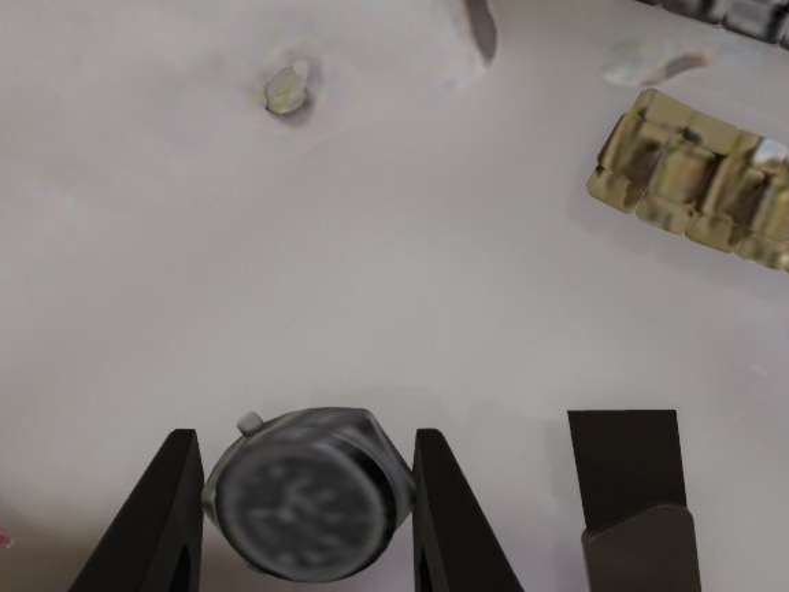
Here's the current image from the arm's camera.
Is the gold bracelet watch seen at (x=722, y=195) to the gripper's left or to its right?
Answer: Right.
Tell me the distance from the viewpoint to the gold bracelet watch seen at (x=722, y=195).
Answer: About 122 mm from the camera.
